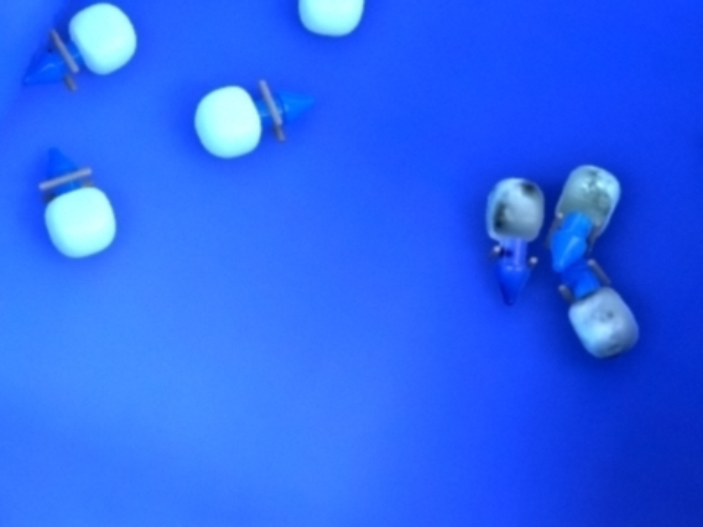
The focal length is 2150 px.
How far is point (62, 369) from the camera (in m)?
0.399
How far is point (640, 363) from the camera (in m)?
0.400
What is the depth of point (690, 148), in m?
0.418
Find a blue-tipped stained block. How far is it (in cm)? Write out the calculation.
Location: (507, 220)
Edge pixels: (514, 178), (514, 304)
Size in pixels = 304 - 178 = 126 px
Actual size ≈ 2.4 cm
Distance from the camera = focal length * actual size / size in pixels = 2150 * 2.4 / 126 = 41.0 cm
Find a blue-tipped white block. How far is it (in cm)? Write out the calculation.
Location: (90, 214)
Edge pixels: (45, 209), (100, 191)
Size in pixels = sqrt((100 - 45)^2 + (209 - 191)^2) = 58 px
Actual size ≈ 1.1 cm
Distance from the camera = focal length * actual size / size in pixels = 2150 * 1.1 / 58 = 40.8 cm
